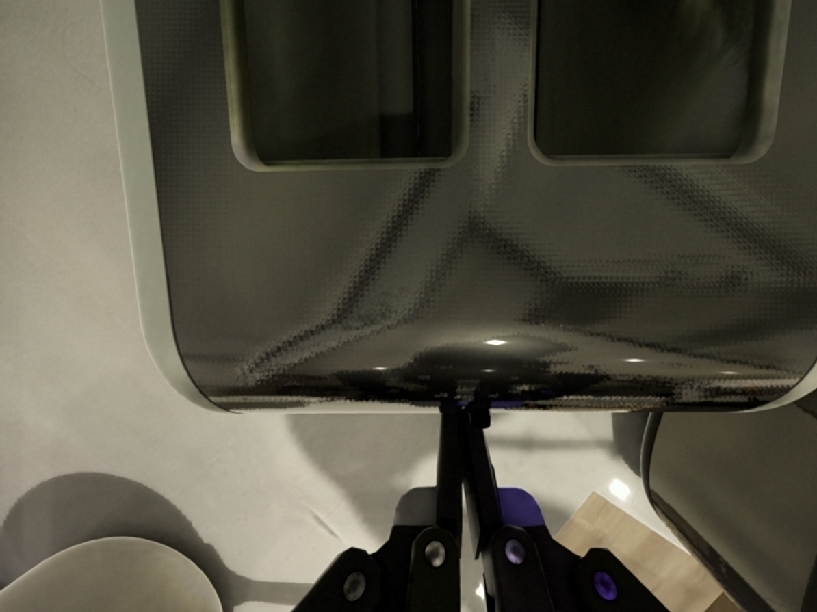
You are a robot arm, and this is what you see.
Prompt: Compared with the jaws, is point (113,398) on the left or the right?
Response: Left.

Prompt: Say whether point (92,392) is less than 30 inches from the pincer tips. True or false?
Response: True.

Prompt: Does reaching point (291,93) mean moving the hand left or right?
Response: Left.

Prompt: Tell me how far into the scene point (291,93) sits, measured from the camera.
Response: About 2.9 inches.

